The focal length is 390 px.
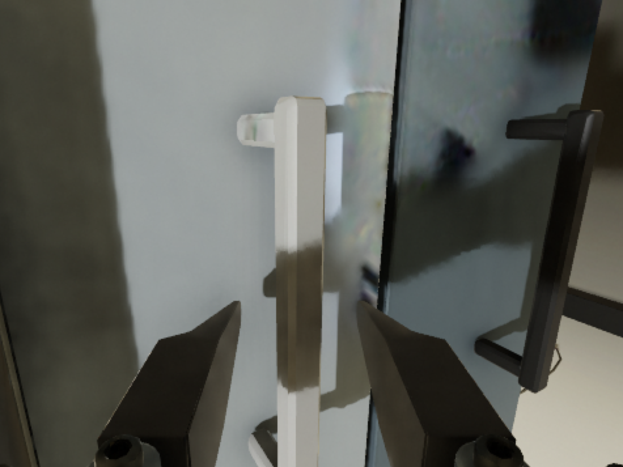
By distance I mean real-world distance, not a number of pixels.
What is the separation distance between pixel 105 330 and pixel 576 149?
171 mm

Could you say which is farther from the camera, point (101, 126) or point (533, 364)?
point (533, 364)

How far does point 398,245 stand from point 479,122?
0.06 meters

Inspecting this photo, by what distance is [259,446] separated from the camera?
0.13m

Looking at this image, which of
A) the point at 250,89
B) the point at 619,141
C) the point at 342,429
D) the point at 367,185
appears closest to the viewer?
the point at 250,89

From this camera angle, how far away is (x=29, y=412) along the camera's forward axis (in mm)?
96

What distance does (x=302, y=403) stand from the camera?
0.10m

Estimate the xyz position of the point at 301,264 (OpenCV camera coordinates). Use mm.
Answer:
(-2, 7, 90)

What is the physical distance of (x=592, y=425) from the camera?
665mm

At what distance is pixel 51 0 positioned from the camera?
8.0cm

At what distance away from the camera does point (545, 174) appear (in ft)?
0.65

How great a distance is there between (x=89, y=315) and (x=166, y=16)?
78 millimetres

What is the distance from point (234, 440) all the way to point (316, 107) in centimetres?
11.6

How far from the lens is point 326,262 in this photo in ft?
0.45

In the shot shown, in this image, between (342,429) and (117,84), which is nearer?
(117,84)

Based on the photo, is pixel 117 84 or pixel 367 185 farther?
pixel 367 185

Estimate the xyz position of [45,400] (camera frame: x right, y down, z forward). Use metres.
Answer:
(-0.070, 0.044, 0.098)

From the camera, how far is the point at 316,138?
84 millimetres

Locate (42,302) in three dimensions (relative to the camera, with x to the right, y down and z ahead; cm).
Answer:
(-6.6, 1.7, 9.2)

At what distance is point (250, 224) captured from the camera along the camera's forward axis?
0.12 m

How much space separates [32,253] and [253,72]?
7.2cm

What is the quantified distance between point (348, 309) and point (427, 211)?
0.05 m

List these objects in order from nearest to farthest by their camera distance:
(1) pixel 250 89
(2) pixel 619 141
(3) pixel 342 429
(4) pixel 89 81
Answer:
(4) pixel 89 81 < (1) pixel 250 89 < (3) pixel 342 429 < (2) pixel 619 141
